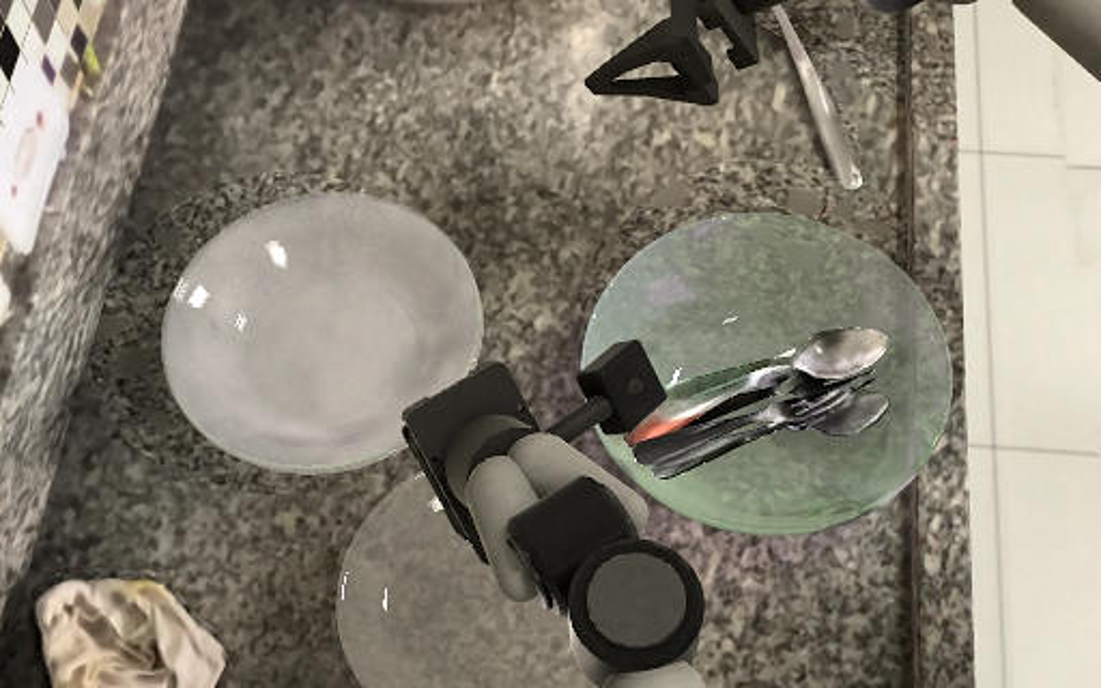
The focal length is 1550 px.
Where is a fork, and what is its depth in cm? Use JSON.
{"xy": [689, 437], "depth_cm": 102.1}
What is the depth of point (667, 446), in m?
1.01
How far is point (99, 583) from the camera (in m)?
1.02
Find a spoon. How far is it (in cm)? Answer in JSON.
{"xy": [816, 353], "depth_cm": 106.7}
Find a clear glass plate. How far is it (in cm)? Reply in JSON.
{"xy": [321, 360], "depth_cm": 109.9}
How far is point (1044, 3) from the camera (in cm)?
85.0
